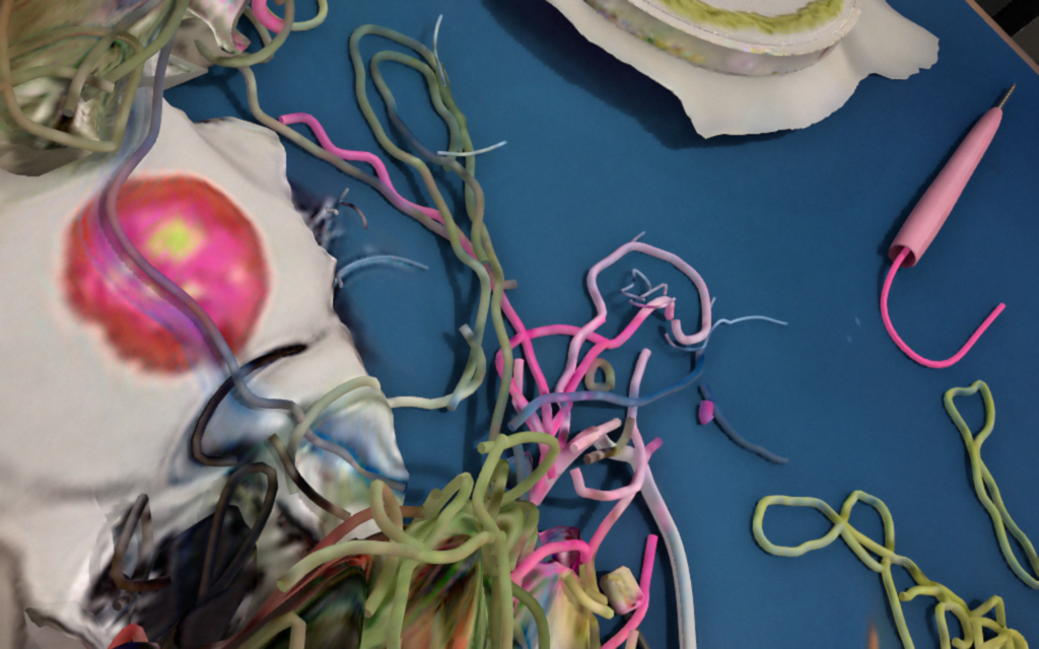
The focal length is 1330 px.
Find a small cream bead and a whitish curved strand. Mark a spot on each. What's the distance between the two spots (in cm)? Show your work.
Small cream bead: pixel (617, 587), depth ≈ 37.4 cm
Whitish curved strand: pixel (686, 617), depth ≈ 38.3 cm
Difference in the image plane ≈ 2.3 cm
Depth difference = 38.3 − 37.4 = 0.9 cm
Straight-line distance = √(difference in the image plane² + depth difference²) = √(2.3² + 0.9²) = 2.5 cm
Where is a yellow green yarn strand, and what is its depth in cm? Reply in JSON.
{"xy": [849, 534], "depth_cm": 42.6}
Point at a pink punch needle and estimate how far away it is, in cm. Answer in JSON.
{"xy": [968, 160], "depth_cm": 51.7}
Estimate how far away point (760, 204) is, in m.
0.47
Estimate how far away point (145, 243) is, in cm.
34.8
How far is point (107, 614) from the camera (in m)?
0.31
